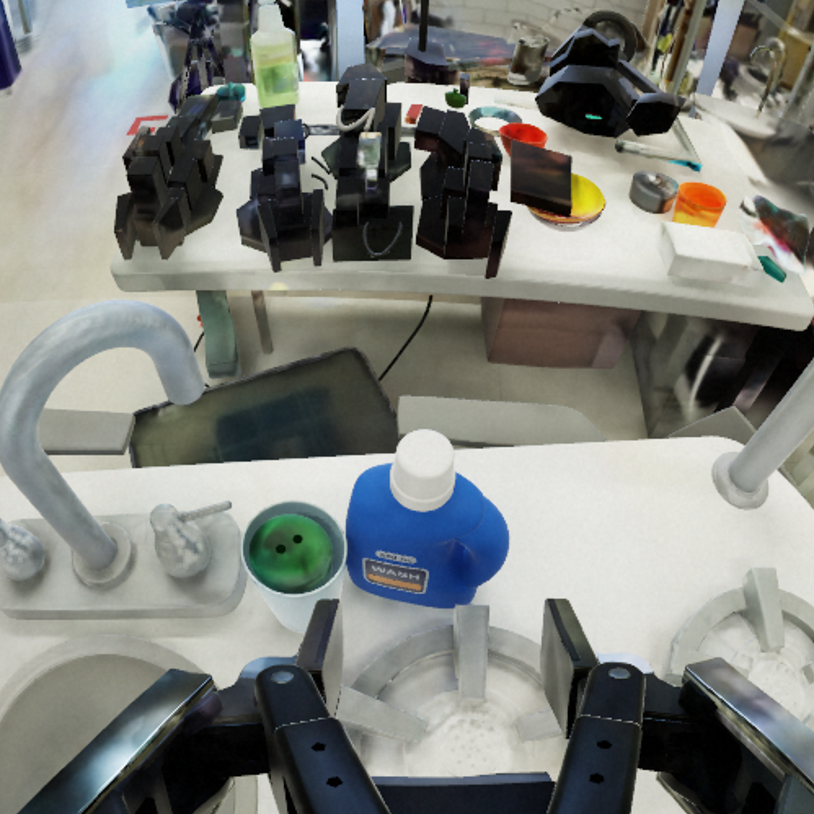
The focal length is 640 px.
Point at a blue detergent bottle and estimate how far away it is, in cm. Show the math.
Location: (447, 552)
Endpoints: (345, 524), (508, 549)
Span in the image = √((508 − 345)² + (549 − 524)²) = 165 px
True span ≈ 7.1 cm
Distance = focal length × true span ÷ span in the image = 640 × 7.1 ÷ 165 = 27.5 cm
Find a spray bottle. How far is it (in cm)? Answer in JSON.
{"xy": [265, 64], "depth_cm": 100.6}
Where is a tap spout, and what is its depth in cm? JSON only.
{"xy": [51, 349], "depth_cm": 20.8}
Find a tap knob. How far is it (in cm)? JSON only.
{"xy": [173, 535], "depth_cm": 28.6}
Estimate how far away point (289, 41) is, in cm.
98.3
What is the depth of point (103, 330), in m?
0.220
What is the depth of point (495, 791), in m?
0.093
